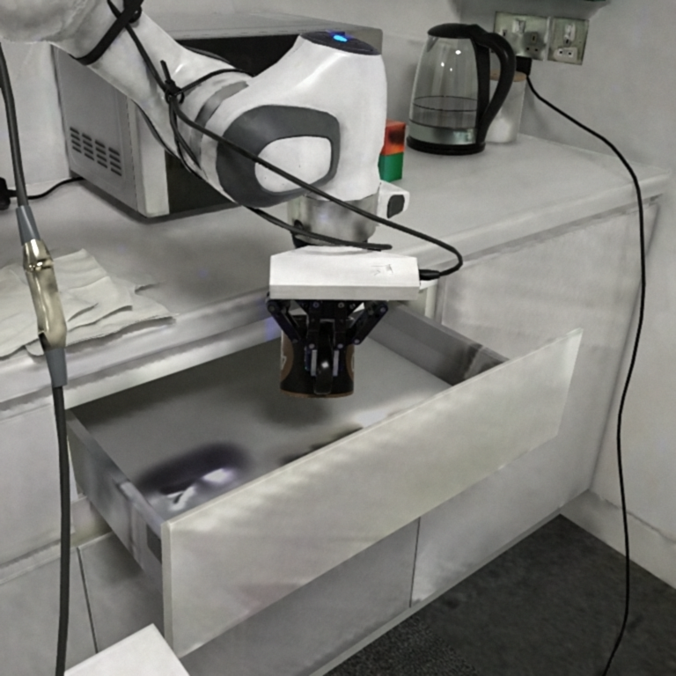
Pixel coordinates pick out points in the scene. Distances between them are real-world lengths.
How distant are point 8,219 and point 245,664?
0.777m

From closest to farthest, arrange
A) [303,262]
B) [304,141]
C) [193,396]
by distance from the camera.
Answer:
1. [304,141]
2. [303,262]
3. [193,396]

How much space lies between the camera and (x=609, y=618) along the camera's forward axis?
1.594 meters

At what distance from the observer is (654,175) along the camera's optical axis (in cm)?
140.7

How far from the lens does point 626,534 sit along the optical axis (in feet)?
4.860

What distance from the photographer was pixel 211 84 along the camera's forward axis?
1.997ft

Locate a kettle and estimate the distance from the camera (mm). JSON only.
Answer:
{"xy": [459, 101], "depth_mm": 1442}

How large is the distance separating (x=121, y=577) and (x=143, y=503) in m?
0.241

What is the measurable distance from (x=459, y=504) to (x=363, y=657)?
377mm

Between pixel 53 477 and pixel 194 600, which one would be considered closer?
pixel 194 600

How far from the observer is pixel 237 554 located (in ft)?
2.271

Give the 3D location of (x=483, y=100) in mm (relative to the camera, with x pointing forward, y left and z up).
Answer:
(1457, -288, 468)

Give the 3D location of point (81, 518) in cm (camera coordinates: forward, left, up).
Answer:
(88.3, 30.7, -21.7)

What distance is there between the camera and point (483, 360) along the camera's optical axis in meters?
1.047

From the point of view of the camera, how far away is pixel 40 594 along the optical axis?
0.863 metres

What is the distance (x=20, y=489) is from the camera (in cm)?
79.0

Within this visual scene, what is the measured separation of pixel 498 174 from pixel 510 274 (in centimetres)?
25.2
